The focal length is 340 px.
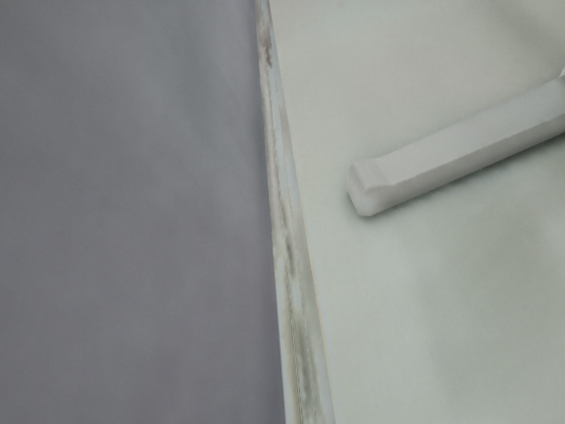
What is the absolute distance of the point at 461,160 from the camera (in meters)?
0.220

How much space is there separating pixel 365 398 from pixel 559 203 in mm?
168

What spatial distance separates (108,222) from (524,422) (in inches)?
8.07

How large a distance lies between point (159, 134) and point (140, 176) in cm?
3.0

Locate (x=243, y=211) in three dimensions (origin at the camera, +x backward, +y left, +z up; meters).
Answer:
(-0.240, 0.027, 0.000)

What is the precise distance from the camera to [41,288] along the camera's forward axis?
8.9 centimetres

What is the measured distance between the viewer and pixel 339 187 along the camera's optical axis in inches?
10.44

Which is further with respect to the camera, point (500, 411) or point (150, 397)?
point (500, 411)

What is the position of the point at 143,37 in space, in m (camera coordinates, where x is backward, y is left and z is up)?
(-0.171, 0.068, 0.086)

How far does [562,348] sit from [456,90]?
0.667 ft

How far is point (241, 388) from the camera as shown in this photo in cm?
17.1

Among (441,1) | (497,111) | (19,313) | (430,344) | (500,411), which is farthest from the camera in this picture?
(441,1)

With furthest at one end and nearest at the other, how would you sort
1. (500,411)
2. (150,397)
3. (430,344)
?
1. (430,344)
2. (500,411)
3. (150,397)

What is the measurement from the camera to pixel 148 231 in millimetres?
135

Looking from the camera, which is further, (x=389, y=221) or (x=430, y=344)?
(x=389, y=221)

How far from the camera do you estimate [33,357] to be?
0.082 meters

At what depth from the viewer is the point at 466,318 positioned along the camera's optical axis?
0.617 ft

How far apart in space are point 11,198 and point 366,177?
18.6 centimetres

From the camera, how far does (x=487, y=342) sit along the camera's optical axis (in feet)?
0.587

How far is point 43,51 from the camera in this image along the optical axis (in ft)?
0.359

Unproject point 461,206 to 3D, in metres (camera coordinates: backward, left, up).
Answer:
(-0.223, -0.122, 0.004)

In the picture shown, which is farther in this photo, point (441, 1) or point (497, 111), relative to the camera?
point (441, 1)
